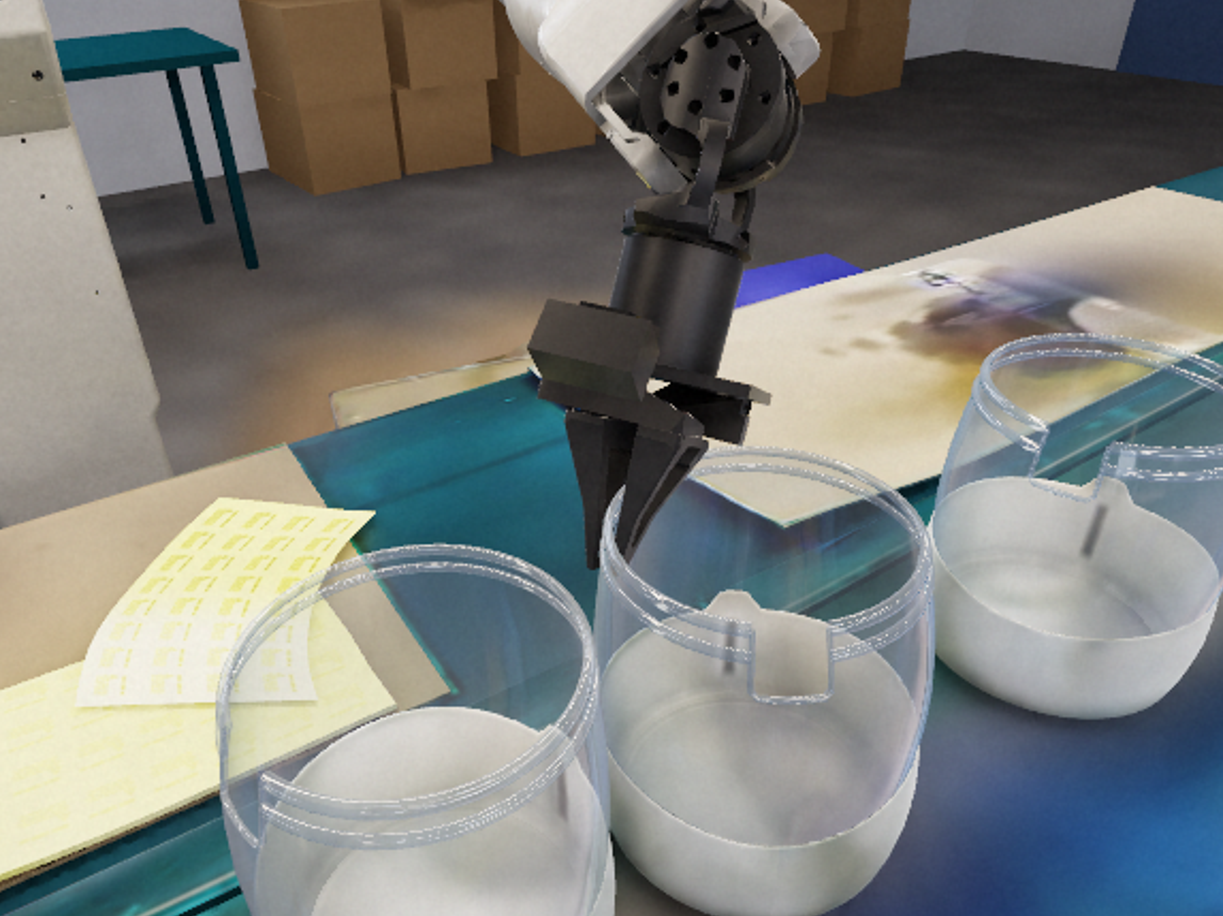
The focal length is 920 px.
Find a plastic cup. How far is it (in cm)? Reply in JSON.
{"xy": [453, 673], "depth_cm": 46.7}
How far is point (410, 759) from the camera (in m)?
0.49
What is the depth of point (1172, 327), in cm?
98.3
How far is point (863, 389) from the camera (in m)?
0.89
